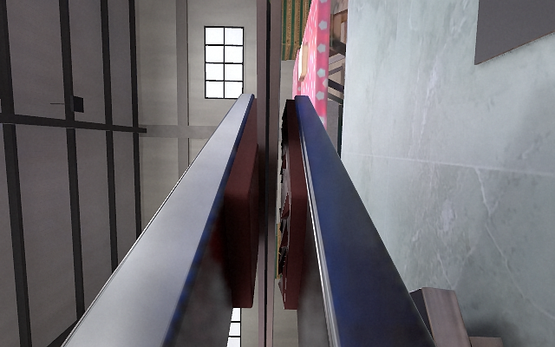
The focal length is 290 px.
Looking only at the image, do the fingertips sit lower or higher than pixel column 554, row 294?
Higher
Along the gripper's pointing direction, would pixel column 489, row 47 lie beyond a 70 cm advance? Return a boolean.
False
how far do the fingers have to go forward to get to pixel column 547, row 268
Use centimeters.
12.1 cm
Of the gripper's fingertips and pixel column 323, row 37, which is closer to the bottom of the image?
The gripper's fingertips
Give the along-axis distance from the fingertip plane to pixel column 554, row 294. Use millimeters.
104 mm
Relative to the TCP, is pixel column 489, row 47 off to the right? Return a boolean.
True
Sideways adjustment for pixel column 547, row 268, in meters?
Right by 0.251 m
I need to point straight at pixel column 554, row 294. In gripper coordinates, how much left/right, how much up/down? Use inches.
Right by 9.9 in, then down by 7.7 in
